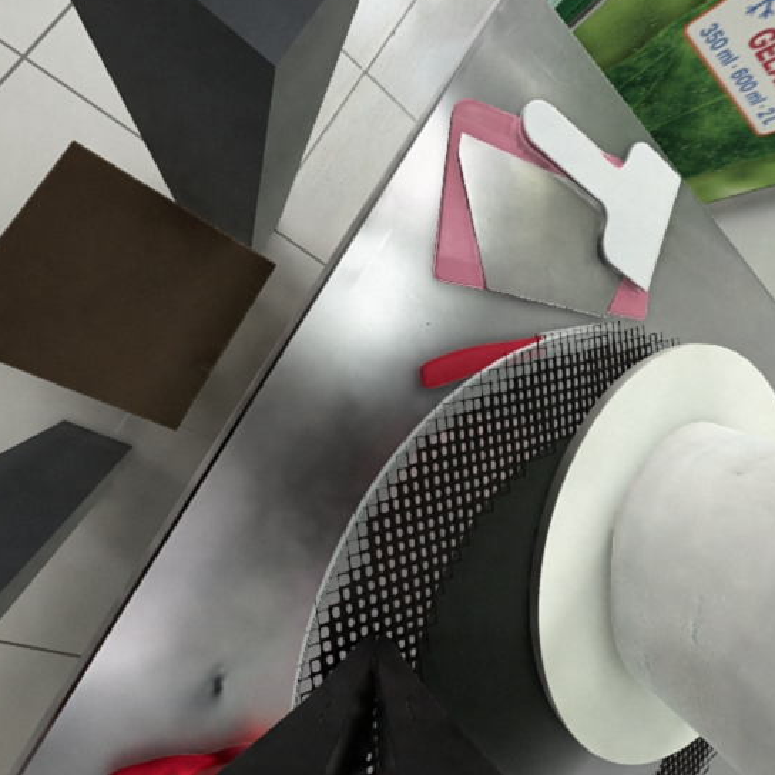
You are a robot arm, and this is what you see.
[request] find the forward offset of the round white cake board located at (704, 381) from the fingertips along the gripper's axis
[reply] 6 centimeters
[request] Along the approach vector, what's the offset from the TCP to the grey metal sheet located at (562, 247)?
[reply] 15 centimeters
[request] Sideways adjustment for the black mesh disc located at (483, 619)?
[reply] Right by 4 centimeters
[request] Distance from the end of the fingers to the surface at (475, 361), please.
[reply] 16 centimeters
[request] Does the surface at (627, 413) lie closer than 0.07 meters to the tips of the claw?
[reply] Nope
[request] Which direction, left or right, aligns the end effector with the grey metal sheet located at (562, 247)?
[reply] Right
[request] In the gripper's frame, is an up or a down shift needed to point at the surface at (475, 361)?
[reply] Up
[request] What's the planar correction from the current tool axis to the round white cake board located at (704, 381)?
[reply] Right by 17 centimeters / up by 9 centimeters
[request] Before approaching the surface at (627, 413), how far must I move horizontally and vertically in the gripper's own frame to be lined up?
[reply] Right by 11 centimeters / up by 7 centimeters
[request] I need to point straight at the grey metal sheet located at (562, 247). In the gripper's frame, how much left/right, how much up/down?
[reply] Right by 13 centimeters / up by 18 centimeters
